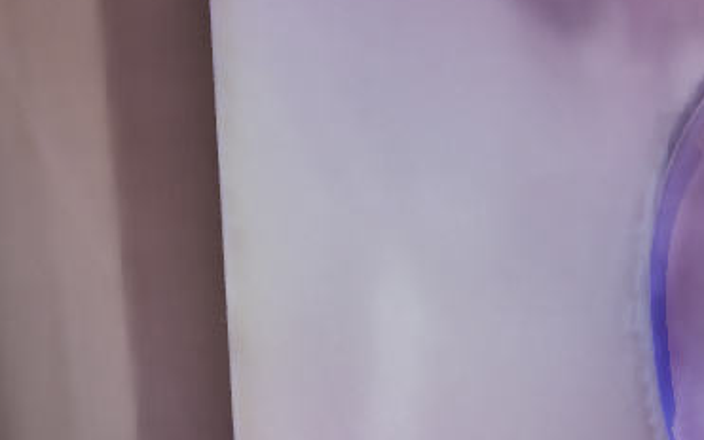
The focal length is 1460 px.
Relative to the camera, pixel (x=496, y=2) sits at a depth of 5.1 inches.
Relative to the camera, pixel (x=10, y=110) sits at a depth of 6.3 inches.
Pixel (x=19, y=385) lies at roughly 6.9 inches from the camera.
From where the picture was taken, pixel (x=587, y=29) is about 5.1 inches away.
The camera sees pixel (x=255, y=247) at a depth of 5.5 inches.
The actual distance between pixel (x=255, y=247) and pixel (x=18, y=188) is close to 1.4 inches.
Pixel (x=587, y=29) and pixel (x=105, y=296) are 2.7 inches apart.
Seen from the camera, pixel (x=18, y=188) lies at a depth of 6.4 inches.
